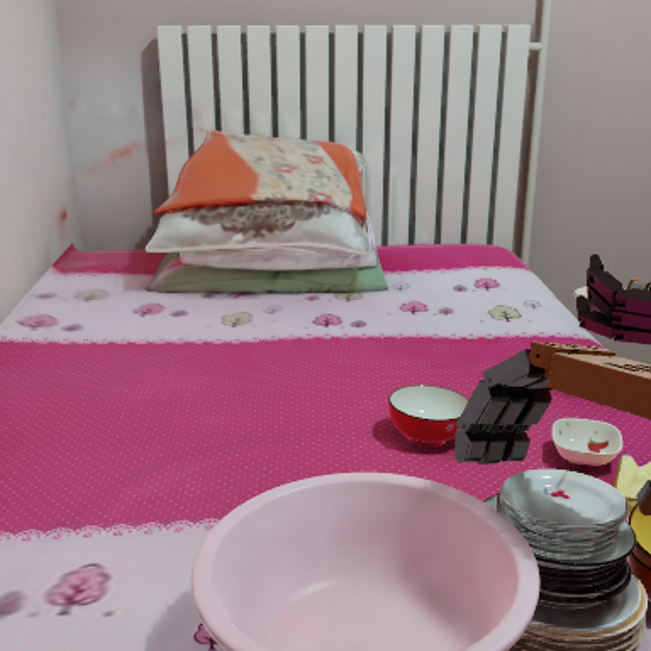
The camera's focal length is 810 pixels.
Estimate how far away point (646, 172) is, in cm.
252.4
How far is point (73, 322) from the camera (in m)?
1.796
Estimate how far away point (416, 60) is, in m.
2.280
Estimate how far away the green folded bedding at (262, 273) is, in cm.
201.6
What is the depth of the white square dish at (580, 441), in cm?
120.9
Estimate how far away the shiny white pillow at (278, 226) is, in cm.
194.2
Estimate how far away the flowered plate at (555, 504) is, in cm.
91.0
